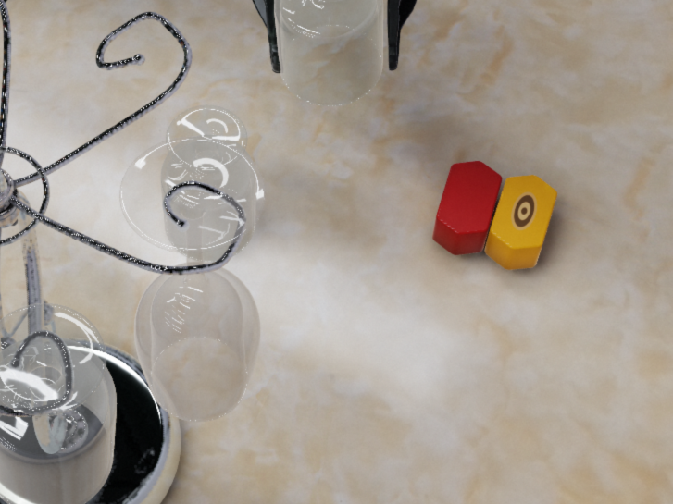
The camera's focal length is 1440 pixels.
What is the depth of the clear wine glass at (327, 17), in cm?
88.5
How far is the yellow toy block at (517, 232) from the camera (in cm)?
105.8
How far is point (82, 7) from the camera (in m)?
1.191
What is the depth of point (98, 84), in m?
1.150
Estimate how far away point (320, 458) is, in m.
0.982
